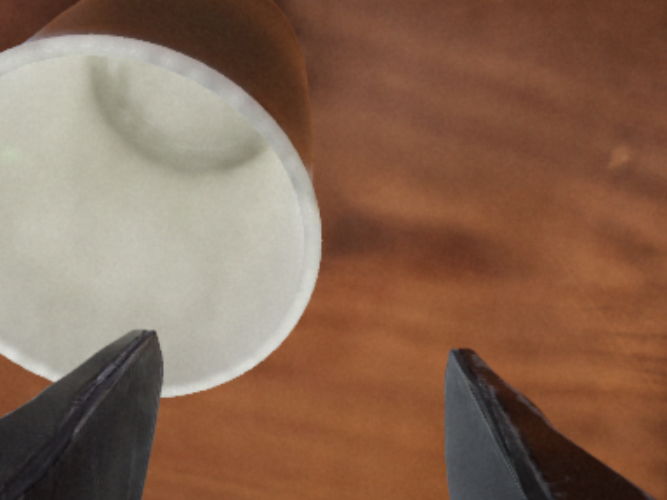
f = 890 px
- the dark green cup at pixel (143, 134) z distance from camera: 11.2 inches
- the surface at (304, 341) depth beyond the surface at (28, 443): 9.4 inches
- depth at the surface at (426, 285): 12.7 inches
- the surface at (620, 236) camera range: 12.2 inches
